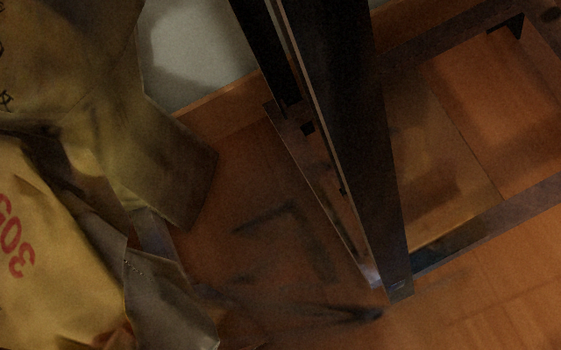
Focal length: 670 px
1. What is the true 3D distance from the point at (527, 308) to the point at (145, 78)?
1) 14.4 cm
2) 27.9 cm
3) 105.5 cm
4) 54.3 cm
4
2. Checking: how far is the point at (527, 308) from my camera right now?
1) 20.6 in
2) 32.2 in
2
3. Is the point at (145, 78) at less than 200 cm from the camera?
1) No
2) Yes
2
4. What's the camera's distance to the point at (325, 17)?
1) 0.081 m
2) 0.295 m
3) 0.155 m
2
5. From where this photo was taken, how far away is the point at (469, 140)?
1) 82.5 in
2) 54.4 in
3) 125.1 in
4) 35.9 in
4
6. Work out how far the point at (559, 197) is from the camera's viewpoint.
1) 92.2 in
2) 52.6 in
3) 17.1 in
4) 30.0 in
4
